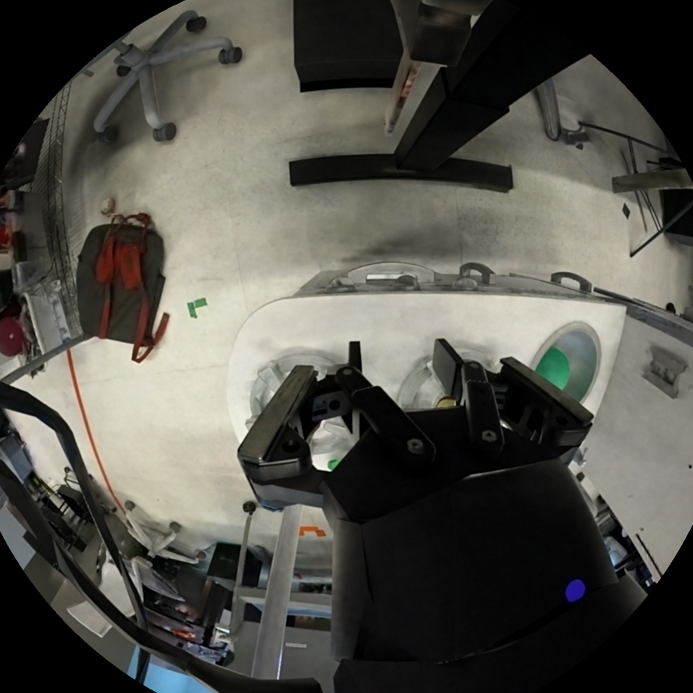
estimated 3D distance, the point at 245,358 to the grey panel at pixel 642,310 = 0.627 meters
nearest pick (the grey panel at pixel 642,310, the grey backpack at pixel 114,261) = The grey panel
range offset the office chair at pixel 158,125 behind the point at 362,367 = 0.148 meters
estimated depth of the point at 323,163 = 0.546 meters
3D dist the grey backpack at pixel 114,261 to the office chair at pixel 158,125 = 0.417 meters
closest to lens, the point at 489,102 or the point at 453,114 = The point at 489,102
farther one between the point at 610,497 and the point at 375,507 = The point at 610,497
distance from camera to the point at 245,358 = 0.277 meters
